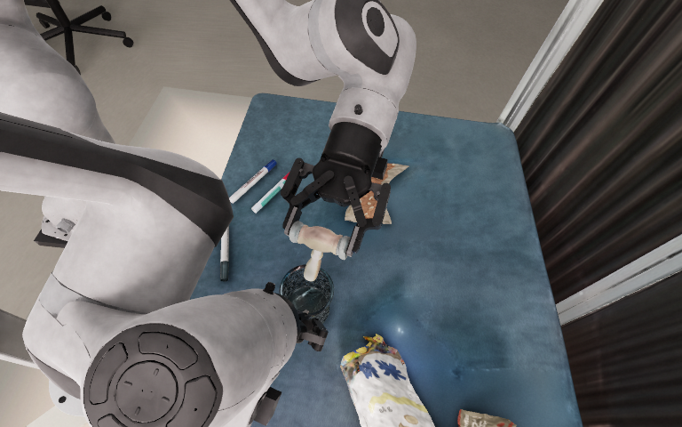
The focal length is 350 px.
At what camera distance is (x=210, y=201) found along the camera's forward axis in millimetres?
256

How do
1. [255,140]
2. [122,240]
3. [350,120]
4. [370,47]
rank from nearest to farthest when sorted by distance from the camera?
[122,240] < [370,47] < [350,120] < [255,140]

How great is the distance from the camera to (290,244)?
71.9 cm

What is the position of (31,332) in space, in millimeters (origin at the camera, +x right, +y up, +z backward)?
(-204, -78, -230)

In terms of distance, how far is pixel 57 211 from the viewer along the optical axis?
24.62 inches

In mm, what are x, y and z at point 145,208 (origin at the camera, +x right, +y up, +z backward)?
(-129, 3, -230)

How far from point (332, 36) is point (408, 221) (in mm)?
455

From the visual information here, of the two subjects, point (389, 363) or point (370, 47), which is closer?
point (370, 47)

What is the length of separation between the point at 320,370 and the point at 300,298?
13.1 cm

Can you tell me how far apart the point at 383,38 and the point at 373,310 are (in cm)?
45.8

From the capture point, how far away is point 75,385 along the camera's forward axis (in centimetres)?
23.0

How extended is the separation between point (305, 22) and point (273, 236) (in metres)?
0.421

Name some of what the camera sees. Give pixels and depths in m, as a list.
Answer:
- blue capped marker (259, 175): 0.792 m
- beige toy (303, 235): 0.455 m

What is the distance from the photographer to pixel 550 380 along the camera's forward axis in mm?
609

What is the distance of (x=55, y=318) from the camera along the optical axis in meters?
0.224

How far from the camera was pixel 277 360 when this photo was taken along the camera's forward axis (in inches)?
11.56

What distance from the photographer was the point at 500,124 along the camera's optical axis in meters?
0.966

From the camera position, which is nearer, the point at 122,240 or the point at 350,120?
the point at 122,240
